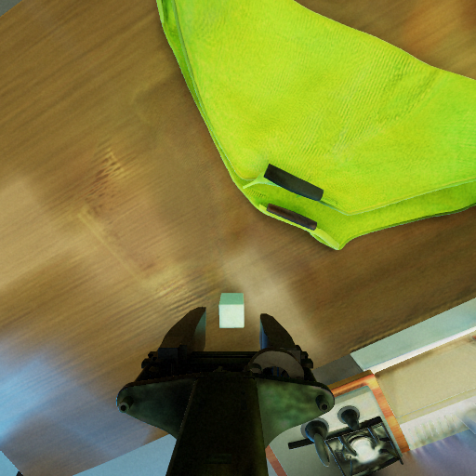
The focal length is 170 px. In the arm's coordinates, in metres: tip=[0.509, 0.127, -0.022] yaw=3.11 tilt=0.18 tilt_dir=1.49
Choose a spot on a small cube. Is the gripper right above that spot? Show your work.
Small cube: pixel (234, 310)
Going straight down, the gripper lands at: (232, 317)
Error right in the picture ≈ 0.002 m
Error up in the picture ≈ 0.007 m
Picture right, in the arm's axes = (cos(yaw), sin(yaw)) = (cos(3.11), sin(3.11)) = (-1.000, 0.032)
Picture up, in the arm's axes = (-sin(yaw), cos(yaw)) = (-0.032, -1.000)
Move = error right × picture right + error up × picture up = 0.002 × (-1.000, 0.032) + 0.007 × (-0.032, -1.000) = (-0.002, -0.007) m
Target = tip + move = (0.509, 0.127) + (-0.002, -0.007) = (0.507, 0.120) m
Length of the move = √((-0.002)² + (-0.007)²) = 0.007 m
Lined up (within 0.02 m)? 0.007 < 0.02, so yes
